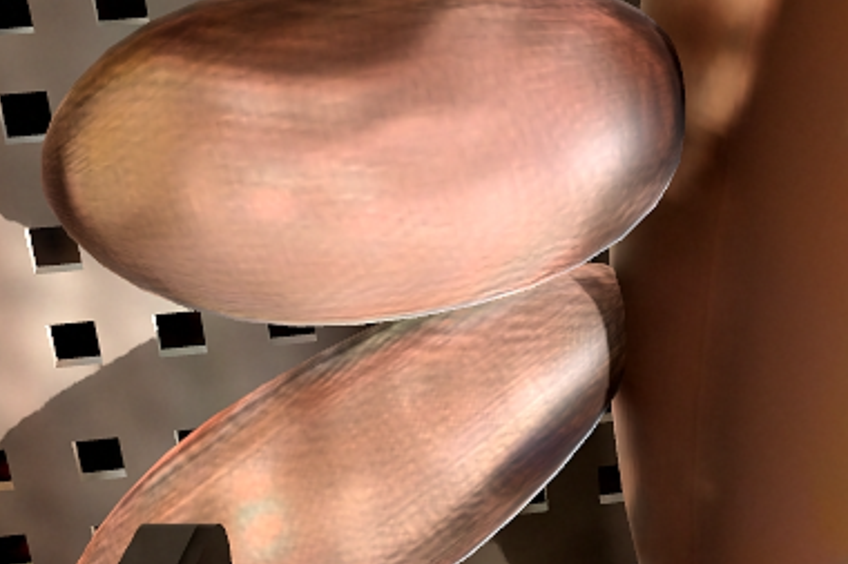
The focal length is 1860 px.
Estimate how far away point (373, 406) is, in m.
0.305
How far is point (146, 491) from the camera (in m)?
0.317
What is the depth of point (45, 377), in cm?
33.1
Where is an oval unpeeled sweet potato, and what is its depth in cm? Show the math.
Pixel: (257, 203)
Edges: (40, 181), (684, 113)
Apparent size = √((684 − 40)² + (181 − 113)²) = 648 px
Real size ≈ 9.9 cm
Depth = focal length × real size ÷ apparent size = 1860 × 9.9 ÷ 648 = 28.4 cm
